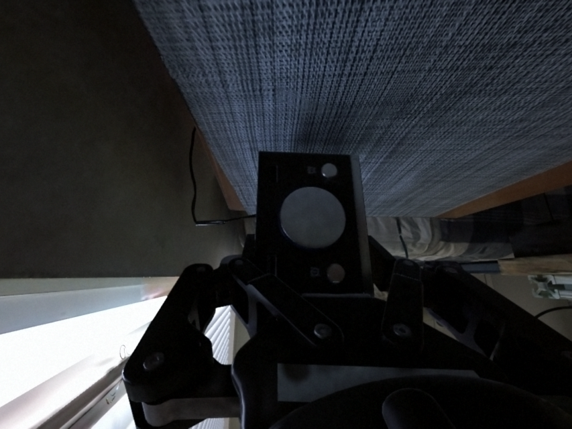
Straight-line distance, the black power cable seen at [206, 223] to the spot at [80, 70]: 141 mm.
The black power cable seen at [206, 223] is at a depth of 193 mm.
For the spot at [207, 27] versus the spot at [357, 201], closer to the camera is the spot at [207, 27].
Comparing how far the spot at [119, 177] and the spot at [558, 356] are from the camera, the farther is the spot at [119, 177].
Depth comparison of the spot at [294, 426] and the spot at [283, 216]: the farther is the spot at [283, 216].
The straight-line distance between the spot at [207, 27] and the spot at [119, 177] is 163 mm.
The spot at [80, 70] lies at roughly 147 mm from the camera.
